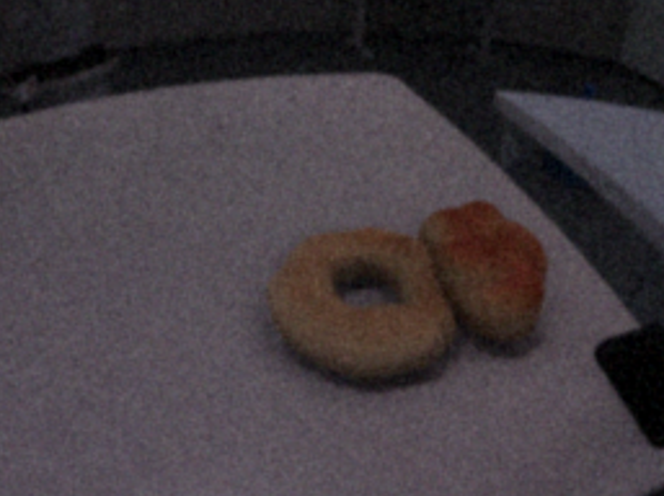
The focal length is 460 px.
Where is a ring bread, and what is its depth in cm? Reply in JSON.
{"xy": [391, 339], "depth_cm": 20.9}
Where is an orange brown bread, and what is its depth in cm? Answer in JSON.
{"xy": [489, 251], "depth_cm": 23.1}
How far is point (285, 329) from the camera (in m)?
0.223
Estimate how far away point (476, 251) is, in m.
0.232
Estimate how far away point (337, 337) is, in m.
0.211
